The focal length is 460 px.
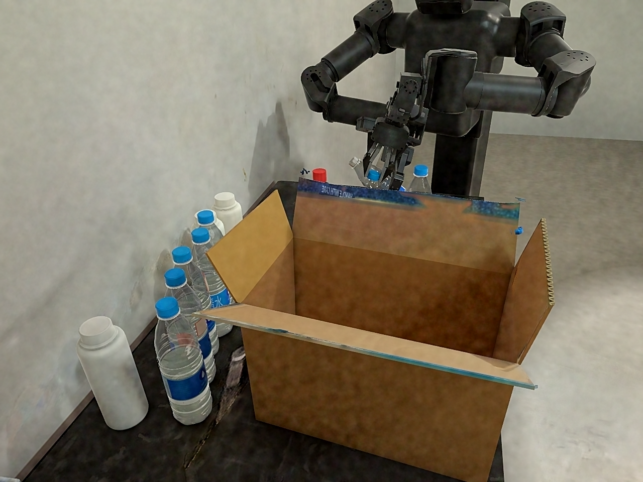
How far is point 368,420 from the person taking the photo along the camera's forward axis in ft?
2.086

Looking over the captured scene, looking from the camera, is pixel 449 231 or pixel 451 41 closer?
pixel 449 231

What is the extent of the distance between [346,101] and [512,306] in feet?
2.833

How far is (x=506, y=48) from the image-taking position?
1.228 metres

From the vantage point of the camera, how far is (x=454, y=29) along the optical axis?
125.1 cm

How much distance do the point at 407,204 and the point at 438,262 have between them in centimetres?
9.9

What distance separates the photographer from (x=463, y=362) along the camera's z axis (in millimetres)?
460

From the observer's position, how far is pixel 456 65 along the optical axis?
913mm

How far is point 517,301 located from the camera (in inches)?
22.76

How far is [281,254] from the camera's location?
72.1cm

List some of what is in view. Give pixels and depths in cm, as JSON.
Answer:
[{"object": "big brown cardboard box", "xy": [360, 350], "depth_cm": 44.5}, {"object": "white bottle", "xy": [116, 368], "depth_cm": 66.0}, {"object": "standing water bottle", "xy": [185, 350], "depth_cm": 64.8}]

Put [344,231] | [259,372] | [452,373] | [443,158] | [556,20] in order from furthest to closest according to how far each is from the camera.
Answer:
[443,158]
[556,20]
[344,231]
[259,372]
[452,373]

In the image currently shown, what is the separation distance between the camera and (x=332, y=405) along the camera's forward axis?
647mm

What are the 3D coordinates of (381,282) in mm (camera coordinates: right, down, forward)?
(97, 67, 739)

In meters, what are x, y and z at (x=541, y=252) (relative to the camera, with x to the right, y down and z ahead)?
(0.260, 0.014, 0.543)

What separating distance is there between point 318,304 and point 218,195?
36.8 cm

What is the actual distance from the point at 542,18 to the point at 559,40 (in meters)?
0.076

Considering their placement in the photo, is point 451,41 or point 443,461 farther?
point 451,41
